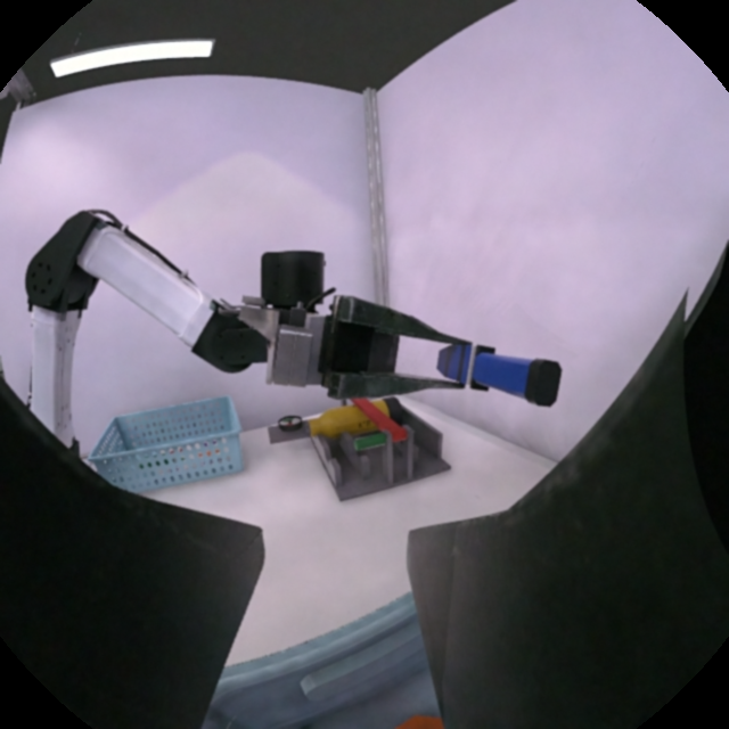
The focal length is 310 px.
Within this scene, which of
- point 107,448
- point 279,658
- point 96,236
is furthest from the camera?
point 107,448

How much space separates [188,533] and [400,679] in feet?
0.846

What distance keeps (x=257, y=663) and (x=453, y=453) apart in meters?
0.494

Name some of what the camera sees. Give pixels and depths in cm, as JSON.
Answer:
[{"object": "bottle", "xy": [337, 416], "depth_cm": 57.0}, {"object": "knife", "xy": [539, 392], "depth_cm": 15.2}, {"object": "sheath", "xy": [457, 366], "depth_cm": 27.0}, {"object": "blue basket", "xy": [128, 465], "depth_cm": 40.1}]

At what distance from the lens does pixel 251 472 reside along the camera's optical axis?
0.514 metres

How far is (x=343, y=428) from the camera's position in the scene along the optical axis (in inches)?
22.36

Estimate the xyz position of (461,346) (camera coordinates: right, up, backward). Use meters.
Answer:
(0.085, 0.015, -0.265)

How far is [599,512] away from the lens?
0.048ft

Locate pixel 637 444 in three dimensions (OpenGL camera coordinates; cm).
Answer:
(1.5, -0.4, -1.2)

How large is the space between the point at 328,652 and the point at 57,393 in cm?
40.6

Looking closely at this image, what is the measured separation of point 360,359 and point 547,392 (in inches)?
6.57

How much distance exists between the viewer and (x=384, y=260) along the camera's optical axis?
0.822 meters

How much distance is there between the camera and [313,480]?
0.492m

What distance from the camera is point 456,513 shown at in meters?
0.389

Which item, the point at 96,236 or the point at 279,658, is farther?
the point at 96,236

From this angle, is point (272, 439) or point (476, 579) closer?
point (476, 579)

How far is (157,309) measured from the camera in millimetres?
276

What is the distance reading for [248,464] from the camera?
0.541m
